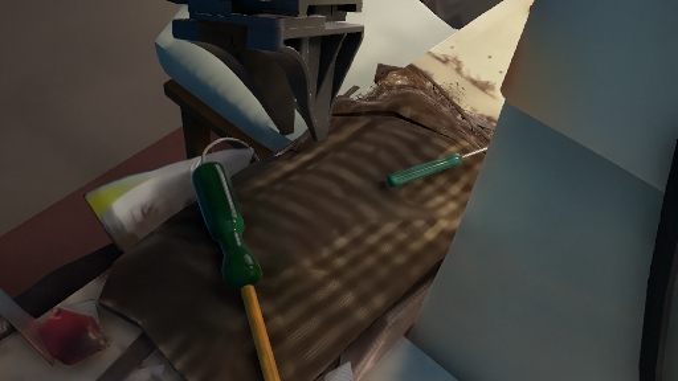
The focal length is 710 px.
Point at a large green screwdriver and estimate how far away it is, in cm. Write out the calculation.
Location: (219, 211)
Edge pixels: (223, 278), (259, 265)
Apparent size = √((259 - 223)² + (278 - 265)²) = 38 px
True size ≈ 2.1 cm
Depth = focal length × true size / apparent size = 710 × 2.1 / 38 = 39.2 cm
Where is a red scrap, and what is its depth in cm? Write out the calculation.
Location: (69, 332)
Edge pixels: (12, 325), (104, 336)
Apparent size = √((104 - 12)² + (336 - 325)²) = 93 px
True size ≈ 5.1 cm
Depth = focal length × true size / apparent size = 710 × 5.1 / 93 = 38.9 cm
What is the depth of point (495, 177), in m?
0.292
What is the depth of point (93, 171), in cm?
144.8
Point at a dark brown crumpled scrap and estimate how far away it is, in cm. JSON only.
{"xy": [407, 105], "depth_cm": 52.3}
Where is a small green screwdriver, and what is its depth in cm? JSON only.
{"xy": [456, 158], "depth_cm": 47.9}
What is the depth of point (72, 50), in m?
1.690
